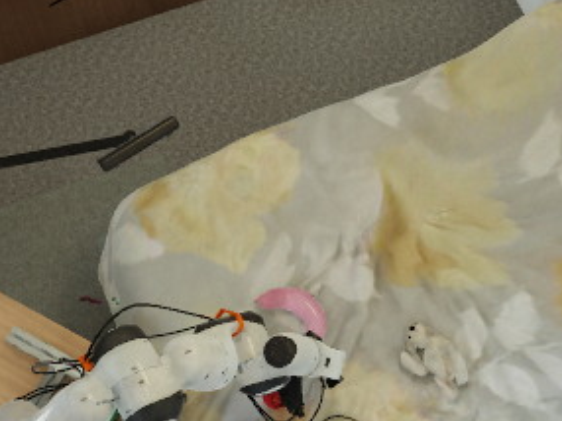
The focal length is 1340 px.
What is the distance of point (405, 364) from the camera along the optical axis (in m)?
3.21

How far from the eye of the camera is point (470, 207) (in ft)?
11.01

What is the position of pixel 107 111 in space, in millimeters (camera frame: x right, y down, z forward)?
(-531, -304, 4182)

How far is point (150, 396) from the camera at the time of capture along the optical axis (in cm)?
247.3

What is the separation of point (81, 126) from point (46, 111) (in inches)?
4.77

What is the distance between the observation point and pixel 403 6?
4274mm

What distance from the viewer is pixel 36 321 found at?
3192 mm

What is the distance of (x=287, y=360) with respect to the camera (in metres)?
2.76

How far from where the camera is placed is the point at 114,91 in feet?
13.79

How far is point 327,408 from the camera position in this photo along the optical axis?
3.19 metres

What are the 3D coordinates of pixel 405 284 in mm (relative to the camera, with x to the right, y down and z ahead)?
(307, 182, 3283)

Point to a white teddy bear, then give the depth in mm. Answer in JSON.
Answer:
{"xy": [437, 364], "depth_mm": 3173}
